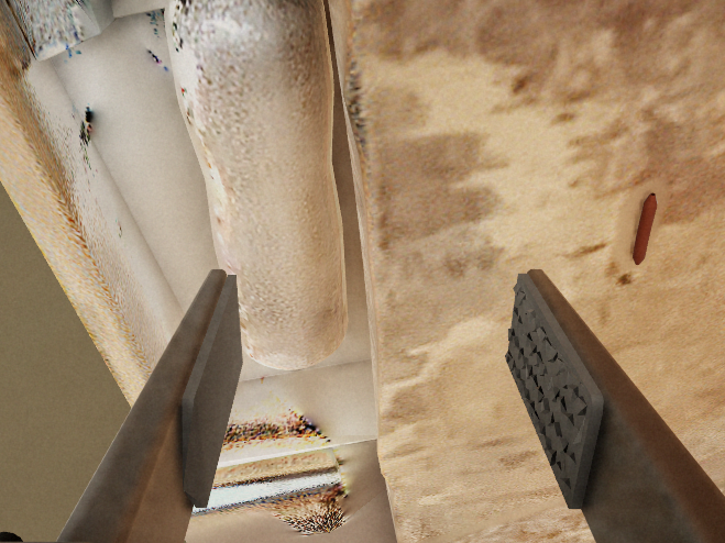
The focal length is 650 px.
Judging from the image, how far is the thin reddish-brown stick at (641, 239) from the bottle at (257, 103) (centimetres)? Use a full sentence. Answer: From the thin reddish-brown stick at (641, 239) to the bottle at (257, 103) it is 14.1 centimetres.
At what distance from the camera does the thin reddish-brown stick at (641, 239) appear (centimetres)? Use a full sentence. Answer: Seen from the camera, the thin reddish-brown stick at (641, 239) lies at a depth of 23.2 centimetres.
The bottle at (257, 103) and the spot at (152, 273): which is further from the camera? Use a full sentence. Answer: Of the bottle at (257, 103) and the spot at (152, 273), the more distant from the viewpoint is the spot at (152, 273).
